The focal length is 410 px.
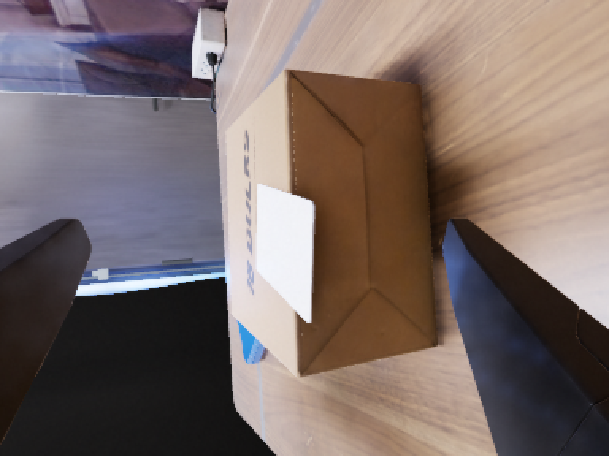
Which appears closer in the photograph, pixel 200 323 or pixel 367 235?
pixel 367 235

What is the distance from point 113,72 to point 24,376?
993 mm

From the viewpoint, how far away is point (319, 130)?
8.10 inches

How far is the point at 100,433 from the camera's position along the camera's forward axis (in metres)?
1.697

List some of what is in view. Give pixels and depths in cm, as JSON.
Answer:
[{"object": "white power outlet box", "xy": [216, 40], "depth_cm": 74.3}, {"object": "white card", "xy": [292, 244], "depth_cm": 19.5}, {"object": "cardboard box", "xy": [359, 125], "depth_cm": 21.4}]

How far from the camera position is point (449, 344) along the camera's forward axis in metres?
0.226

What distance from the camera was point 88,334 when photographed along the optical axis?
1752 millimetres

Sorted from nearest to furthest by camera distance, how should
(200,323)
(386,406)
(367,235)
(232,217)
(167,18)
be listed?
1. (367,235)
2. (386,406)
3. (232,217)
4. (167,18)
5. (200,323)

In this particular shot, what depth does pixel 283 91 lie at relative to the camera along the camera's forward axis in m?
0.202

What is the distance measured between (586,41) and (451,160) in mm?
84

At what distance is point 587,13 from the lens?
0.141 metres

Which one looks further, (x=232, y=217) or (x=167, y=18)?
(x=167, y=18)

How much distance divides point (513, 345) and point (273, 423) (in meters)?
0.553

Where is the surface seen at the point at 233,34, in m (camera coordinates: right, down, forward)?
(-0.122, -0.339, 0.700)

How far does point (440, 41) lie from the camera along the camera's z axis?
0.217 metres

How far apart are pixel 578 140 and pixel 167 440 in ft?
6.413

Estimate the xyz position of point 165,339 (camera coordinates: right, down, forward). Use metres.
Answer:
(-0.584, 0.470, 1.835)

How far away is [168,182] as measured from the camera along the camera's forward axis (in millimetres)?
1977
